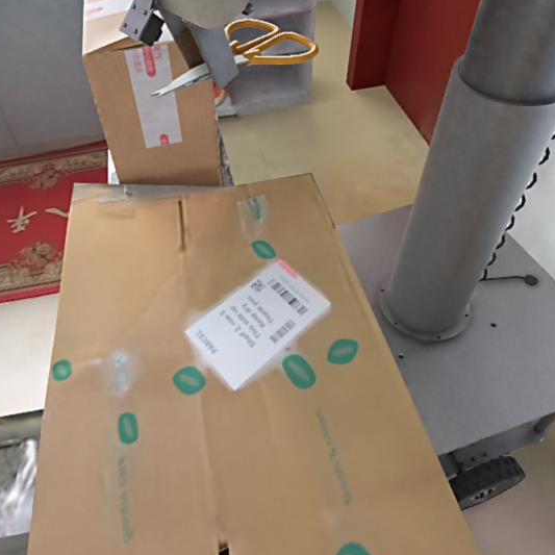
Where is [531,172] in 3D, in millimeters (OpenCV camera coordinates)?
(373, -162, 801)

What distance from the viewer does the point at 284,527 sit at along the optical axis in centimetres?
41.2

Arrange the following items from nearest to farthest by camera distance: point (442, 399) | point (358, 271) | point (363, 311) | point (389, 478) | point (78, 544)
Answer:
point (78, 544) < point (389, 478) < point (363, 311) < point (442, 399) < point (358, 271)

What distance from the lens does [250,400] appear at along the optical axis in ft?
1.550

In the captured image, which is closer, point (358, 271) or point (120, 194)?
point (120, 194)

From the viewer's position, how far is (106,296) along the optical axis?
53.7cm

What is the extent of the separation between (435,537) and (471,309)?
32.97 inches

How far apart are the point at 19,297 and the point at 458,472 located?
1.378 metres

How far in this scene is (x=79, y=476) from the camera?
1.394 feet

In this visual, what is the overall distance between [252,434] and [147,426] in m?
0.095

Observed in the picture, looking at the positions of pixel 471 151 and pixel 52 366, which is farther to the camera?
pixel 471 151

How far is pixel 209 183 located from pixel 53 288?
1166 mm

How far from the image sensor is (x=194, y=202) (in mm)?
628

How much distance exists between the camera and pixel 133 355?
495 mm

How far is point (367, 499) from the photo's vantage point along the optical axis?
0.428 m

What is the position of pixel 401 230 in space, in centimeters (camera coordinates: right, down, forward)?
(30.5, -12.5, 132.6)

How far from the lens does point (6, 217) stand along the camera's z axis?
1.845m

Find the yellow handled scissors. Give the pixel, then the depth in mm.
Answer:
(255, 53), 472 mm
